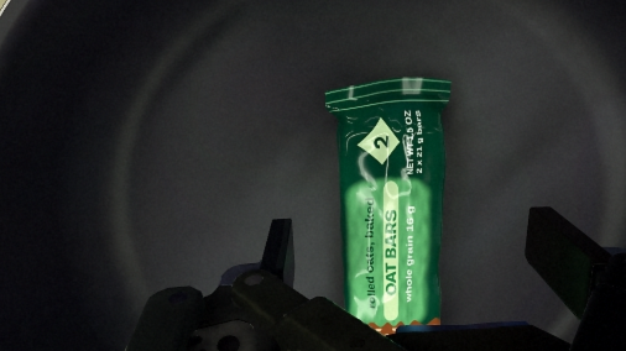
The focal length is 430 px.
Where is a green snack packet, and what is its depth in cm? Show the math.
Position in the image: (396, 120)
Edge pixels: (340, 206), (442, 206)
Size in the image = 442 - 340 = 102 px
Actual size: about 4.0 cm
Distance = focal length * actual size / size in the image = 430 * 4.0 / 102 = 16.9 cm
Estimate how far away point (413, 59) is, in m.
0.173
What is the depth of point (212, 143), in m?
0.182
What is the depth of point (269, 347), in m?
0.113
